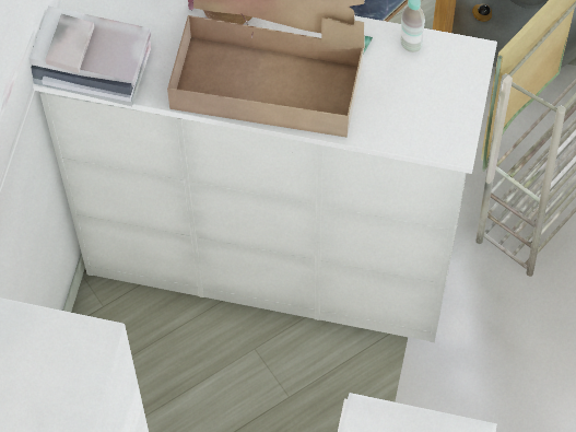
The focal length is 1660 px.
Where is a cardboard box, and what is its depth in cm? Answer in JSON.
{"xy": [330, 74], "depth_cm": 447.3}
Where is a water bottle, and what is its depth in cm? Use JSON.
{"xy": [408, 33], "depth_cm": 442.7}
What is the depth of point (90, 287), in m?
5.451
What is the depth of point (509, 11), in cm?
565.2
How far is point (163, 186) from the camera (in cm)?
481.0
